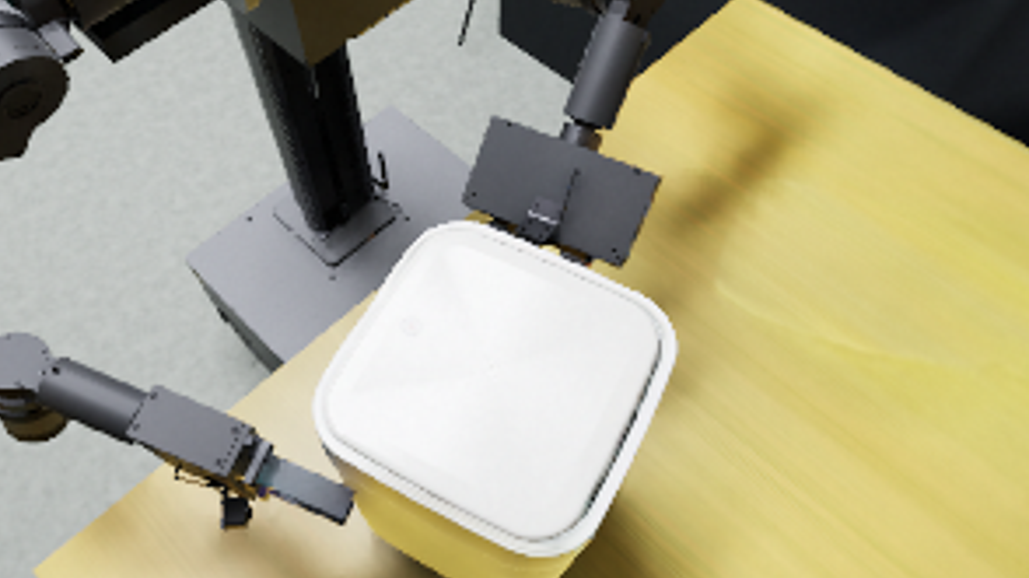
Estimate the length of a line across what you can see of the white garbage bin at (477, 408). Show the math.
Physical size ~ 21.6 cm
Edge pixels: (353, 330), (622, 479)
Size in pixels = sqrt((622 - 353)**2 + (479 - 330)**2) = 308 px
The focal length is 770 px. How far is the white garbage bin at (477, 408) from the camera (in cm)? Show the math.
Depth = focal length * physical size / size in pixels = 770 * 21.6 / 308 = 54.0 cm
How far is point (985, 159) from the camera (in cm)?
97.3
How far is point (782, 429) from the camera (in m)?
0.827
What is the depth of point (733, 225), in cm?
95.0
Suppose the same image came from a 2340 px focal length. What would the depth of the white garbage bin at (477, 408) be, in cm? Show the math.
Depth = focal length * physical size / size in pixels = 2340 * 21.6 / 308 = 164.1 cm
